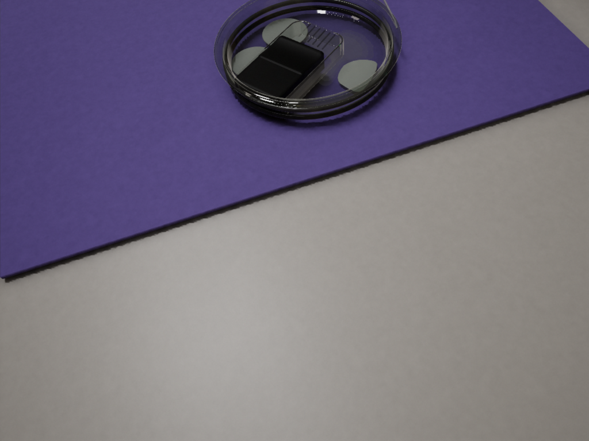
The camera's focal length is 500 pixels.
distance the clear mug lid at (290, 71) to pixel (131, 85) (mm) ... 78
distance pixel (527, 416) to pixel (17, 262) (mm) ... 181
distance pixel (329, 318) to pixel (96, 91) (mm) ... 156
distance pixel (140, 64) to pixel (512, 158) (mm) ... 174
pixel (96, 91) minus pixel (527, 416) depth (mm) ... 90
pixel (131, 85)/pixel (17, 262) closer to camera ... pixel (17, 262)
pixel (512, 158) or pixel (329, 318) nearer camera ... pixel (329, 318)
